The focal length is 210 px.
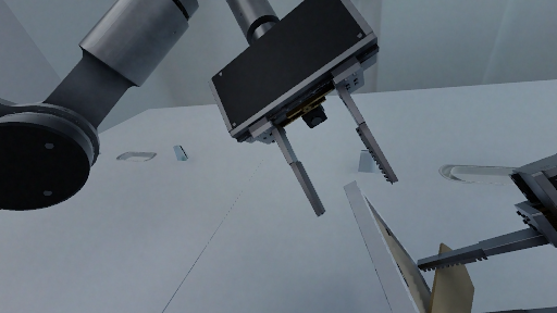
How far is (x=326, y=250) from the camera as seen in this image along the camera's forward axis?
1.329ft

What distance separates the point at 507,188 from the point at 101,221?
1.00 m

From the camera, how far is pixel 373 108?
2.908 ft

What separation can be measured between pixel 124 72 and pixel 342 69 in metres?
0.21

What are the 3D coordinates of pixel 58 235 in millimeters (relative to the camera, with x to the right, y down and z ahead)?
(-613, 220, 590)

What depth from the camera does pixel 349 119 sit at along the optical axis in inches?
33.26

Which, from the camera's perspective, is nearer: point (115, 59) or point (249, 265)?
point (115, 59)

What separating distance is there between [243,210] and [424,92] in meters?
0.91

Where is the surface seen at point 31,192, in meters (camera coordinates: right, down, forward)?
(-0.168, 0.025, 0.144)

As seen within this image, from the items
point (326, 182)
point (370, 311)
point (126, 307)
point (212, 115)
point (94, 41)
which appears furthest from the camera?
point (212, 115)

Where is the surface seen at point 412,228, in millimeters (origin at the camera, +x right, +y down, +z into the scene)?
(259, 140, 409)

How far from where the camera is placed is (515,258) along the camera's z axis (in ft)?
1.10

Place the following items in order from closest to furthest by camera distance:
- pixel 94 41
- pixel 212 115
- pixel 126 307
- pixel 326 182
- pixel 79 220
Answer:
pixel 94 41
pixel 126 307
pixel 326 182
pixel 79 220
pixel 212 115

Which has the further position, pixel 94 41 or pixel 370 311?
pixel 370 311

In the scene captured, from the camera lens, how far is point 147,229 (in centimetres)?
54.2

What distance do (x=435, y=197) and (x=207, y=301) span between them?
0.50 meters

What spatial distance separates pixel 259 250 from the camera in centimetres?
43.2

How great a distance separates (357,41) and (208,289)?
44.2 cm

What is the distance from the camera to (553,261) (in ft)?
1.06

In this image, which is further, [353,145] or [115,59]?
[353,145]

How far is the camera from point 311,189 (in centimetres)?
19.7

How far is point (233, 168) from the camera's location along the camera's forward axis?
2.304ft

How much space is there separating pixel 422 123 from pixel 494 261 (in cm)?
49.2
